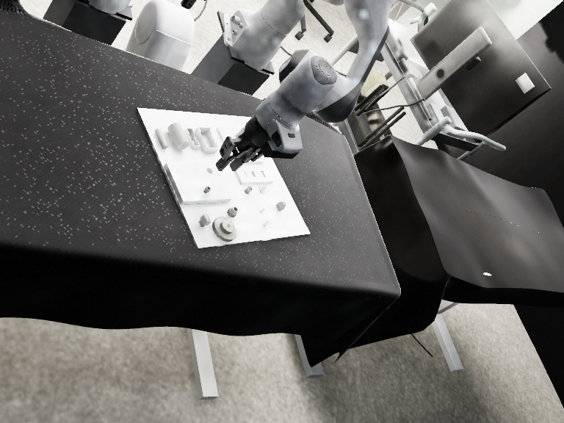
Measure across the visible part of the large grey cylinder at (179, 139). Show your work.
Actual span ≈ 6.7 cm
Endpoints: (172, 123), (184, 149)
Apparent span = √((184 − 172)² + (149 − 123)²) = 29 px
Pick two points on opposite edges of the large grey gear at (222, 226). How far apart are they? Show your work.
Actual span ≈ 6.1 cm
Endpoints: (215, 219), (234, 238)
Apparent span = √((234 − 215)² + (238 − 219)²) = 27 px
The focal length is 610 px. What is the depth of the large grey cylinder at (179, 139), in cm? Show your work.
Depth = focal length × actual span ÷ apparent span = 610 × 6.7 ÷ 29 = 140.9 cm
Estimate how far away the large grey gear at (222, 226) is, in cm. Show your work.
Depth = focal length × actual span ÷ apparent span = 610 × 6.1 ÷ 27 = 137.8 cm
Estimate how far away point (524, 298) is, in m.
2.426
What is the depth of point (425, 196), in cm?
218.1
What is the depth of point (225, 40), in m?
1.880
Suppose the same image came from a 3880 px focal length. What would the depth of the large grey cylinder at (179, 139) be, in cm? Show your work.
Depth = focal length × actual span ÷ apparent span = 3880 × 6.7 ÷ 29 = 896.4 cm
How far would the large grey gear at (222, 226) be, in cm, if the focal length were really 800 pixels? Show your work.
Depth = focal length × actual span ÷ apparent span = 800 × 6.1 ÷ 27 = 180.7 cm
